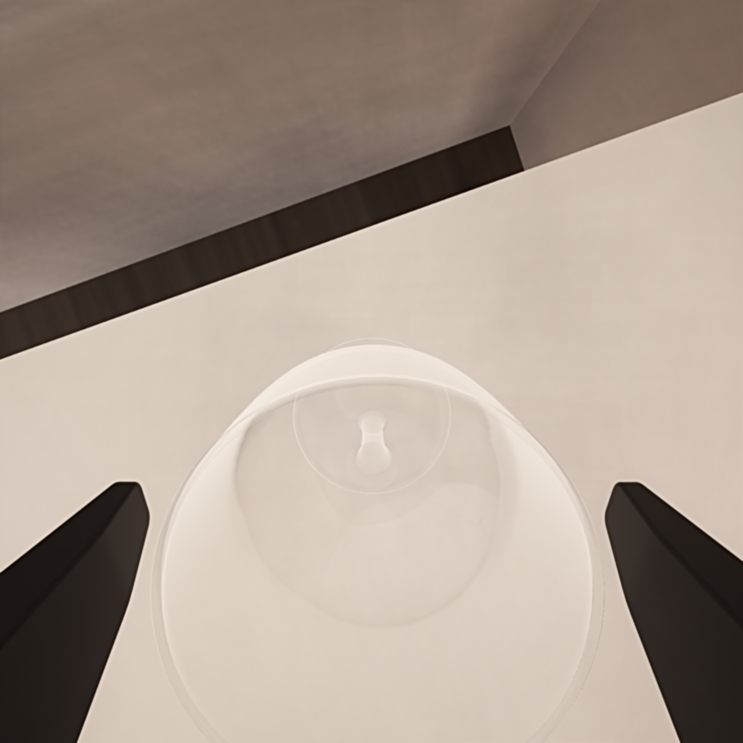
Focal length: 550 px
State the lateral offset of the clear wine glass @ (391, 530) with respect to the gripper tips. Answer in a sentence. Answer: The lateral move that lines the hand up with the clear wine glass @ (391, 530) is 0.4 centimeters right.
how much left or right till im lined up with the spot at (83, 331)
Answer in a sentence. Answer: The left/right gap between the gripper fingers and the spot at (83, 331) measures 10.2 centimeters left.
Quick sanity check: is the spot at (191, 46) closer than 30 centimeters to the end effector tips? Return a boolean. Answer: false
Distance the end effector must still advance to draw level with the clear wine glass @ (391, 530)? Answer in a sentence. Answer: The fingertips would draw level with the clear wine glass @ (391, 530) after a forward move of 1.3 centimeters.
Determine whether the spot at (584, 237) is within 8 centimeters of the end-effector fingertips. Return a boolean. Answer: false
Depth to the spot at (83, 331), please. Answer in a sentence. Answer: The z-distance from the camera to the spot at (83, 331) is 19.2 centimeters.
